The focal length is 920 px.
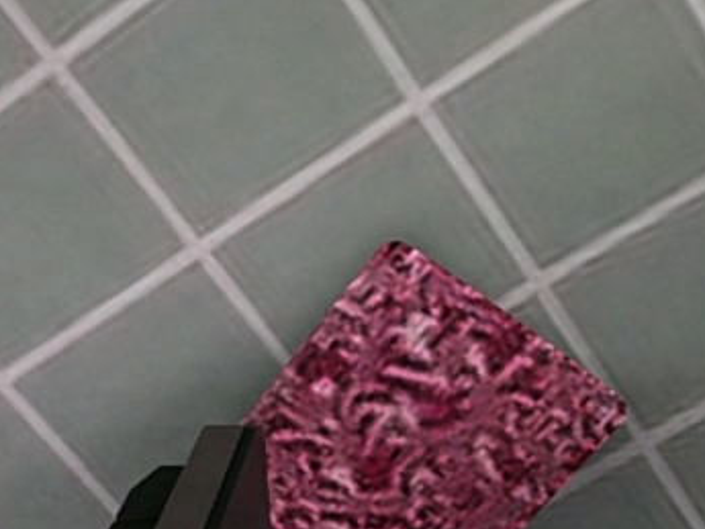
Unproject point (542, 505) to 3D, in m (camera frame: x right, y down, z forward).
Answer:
(0.036, 0.046, 0.173)

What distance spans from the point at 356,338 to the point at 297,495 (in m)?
0.036

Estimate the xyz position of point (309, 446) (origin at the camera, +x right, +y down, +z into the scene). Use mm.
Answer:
(-8, 34, 174)

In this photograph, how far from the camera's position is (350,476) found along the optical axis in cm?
17.6

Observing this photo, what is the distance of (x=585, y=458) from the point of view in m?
0.169

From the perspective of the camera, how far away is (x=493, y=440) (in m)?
0.170

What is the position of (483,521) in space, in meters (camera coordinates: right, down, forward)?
(0.025, 0.050, 0.176)

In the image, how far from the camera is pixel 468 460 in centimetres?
17.2

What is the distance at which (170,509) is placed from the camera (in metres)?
0.100

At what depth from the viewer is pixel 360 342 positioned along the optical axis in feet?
0.540

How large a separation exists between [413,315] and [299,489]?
0.042 meters

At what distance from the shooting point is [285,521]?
180 mm

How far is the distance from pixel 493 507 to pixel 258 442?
74mm

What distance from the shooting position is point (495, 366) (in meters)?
0.165

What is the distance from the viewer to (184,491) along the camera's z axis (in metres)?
0.103
